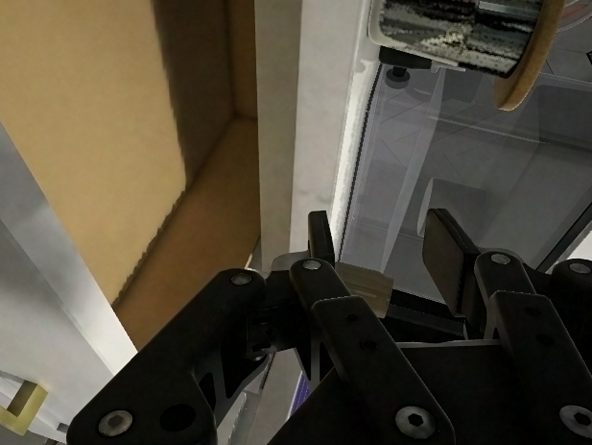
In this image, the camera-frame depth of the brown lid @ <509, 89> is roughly 11.6 in.
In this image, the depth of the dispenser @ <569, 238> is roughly 20.3 in.
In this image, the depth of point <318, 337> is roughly 3.9 in.
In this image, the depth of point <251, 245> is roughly 22.4 in.
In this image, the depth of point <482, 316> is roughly 5.0 in.
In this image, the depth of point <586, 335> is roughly 4.8 in.
